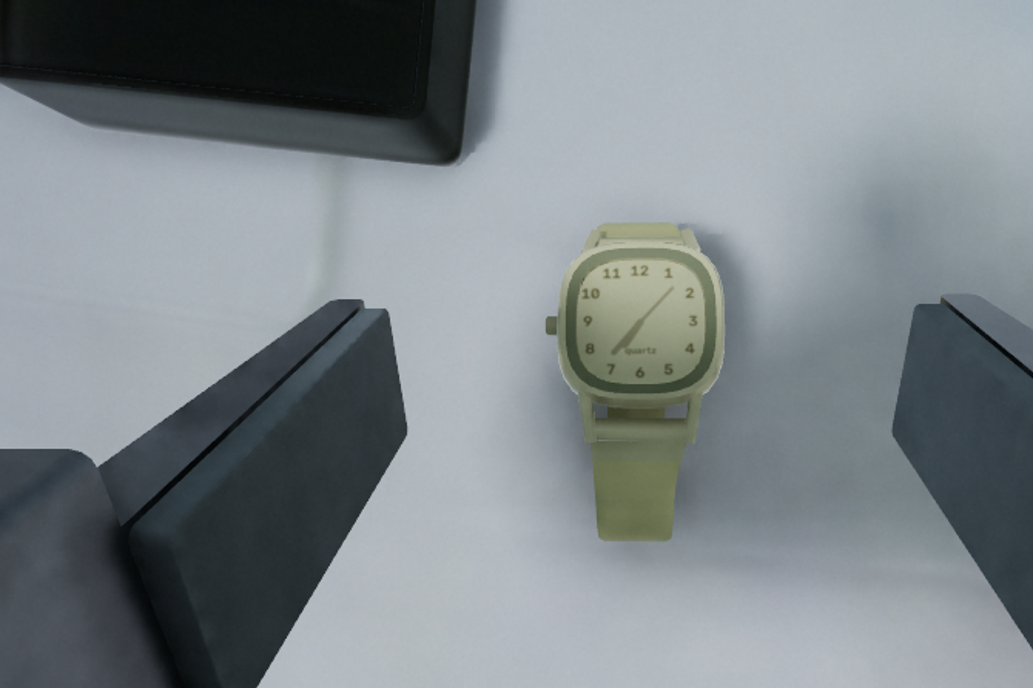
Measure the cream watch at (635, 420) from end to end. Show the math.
Physical size: about 7.0 cm
Edge pixels: (635, 222), (635, 541)
Size in pixels = 541 - 222 = 319 px
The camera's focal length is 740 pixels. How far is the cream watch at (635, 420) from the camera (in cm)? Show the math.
Distance = focal length * physical size / size in pixels = 740 * 7.0 / 319 = 16.2 cm
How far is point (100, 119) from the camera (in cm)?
19.0
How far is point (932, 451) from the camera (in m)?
0.082
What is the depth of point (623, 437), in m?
0.149
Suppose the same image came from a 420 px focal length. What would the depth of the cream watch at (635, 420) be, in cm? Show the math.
Distance = focal length * physical size / size in pixels = 420 * 7.0 / 319 = 9.2 cm
